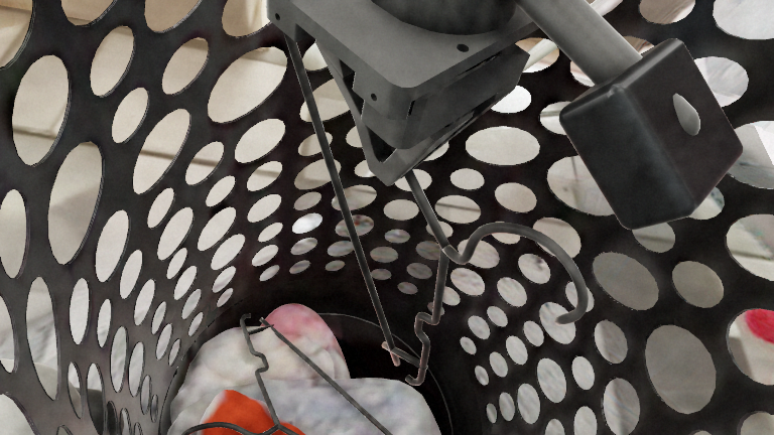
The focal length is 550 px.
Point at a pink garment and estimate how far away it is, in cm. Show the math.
Location: (298, 321)
Edge pixels: (279, 307), (345, 362)
Apparent span = √((345 − 279)² + (362 − 307)²) = 86 px
Actual span ≈ 9.0 cm
Depth = focal length × actual span ÷ apparent span = 550 × 9.0 ÷ 86 = 57.6 cm
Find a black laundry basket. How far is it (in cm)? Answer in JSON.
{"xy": [148, 59], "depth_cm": 30.7}
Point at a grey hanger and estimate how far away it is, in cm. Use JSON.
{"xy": [362, 410], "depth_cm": 47.7}
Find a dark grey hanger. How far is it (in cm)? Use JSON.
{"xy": [567, 318], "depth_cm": 21.6}
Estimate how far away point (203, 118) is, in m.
0.37
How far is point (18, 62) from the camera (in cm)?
23.4
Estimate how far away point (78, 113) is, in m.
0.28
